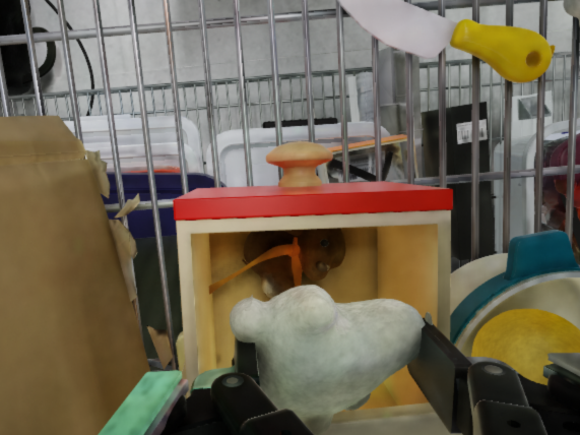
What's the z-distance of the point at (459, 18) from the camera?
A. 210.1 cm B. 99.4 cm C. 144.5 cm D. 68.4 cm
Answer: B
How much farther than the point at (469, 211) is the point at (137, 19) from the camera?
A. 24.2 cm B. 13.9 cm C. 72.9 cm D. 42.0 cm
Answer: B
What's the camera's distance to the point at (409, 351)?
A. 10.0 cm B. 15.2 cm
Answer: B
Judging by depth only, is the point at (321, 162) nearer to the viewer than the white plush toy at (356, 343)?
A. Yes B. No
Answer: B
